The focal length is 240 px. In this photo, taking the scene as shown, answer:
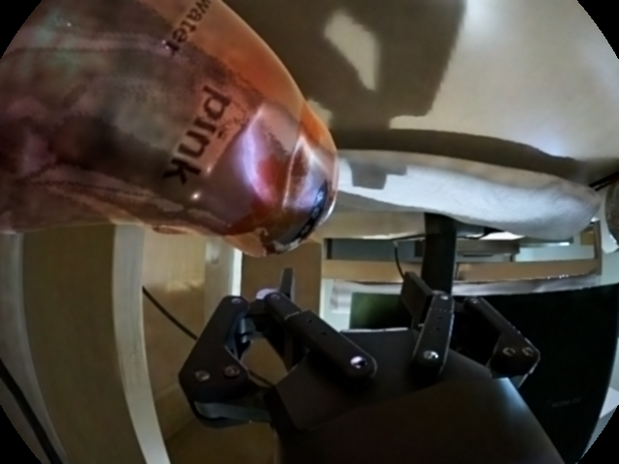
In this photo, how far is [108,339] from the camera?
7.9 cm

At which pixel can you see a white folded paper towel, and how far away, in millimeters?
(459, 192), 121 millimeters

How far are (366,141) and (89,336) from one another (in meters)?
0.188

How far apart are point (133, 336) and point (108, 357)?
1.9cm

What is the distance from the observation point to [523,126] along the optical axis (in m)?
0.081

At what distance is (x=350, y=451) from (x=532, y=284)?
1721 mm

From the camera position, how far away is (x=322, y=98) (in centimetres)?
9.1

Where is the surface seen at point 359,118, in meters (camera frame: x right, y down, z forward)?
(0.023, -0.054, 0.105)

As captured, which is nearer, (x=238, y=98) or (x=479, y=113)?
(x=238, y=98)

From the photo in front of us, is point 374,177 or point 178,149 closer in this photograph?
point 178,149

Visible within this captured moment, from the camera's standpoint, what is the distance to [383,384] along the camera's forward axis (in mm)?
65

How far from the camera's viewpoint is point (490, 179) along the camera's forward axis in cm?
10.6

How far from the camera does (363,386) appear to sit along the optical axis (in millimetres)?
65

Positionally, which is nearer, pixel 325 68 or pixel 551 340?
pixel 325 68

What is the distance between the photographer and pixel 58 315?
0.094 meters

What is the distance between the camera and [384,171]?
0.120 m

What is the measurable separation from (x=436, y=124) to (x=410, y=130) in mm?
14

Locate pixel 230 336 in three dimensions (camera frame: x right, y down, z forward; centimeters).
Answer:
(-3.1, 4.1, 8.6)
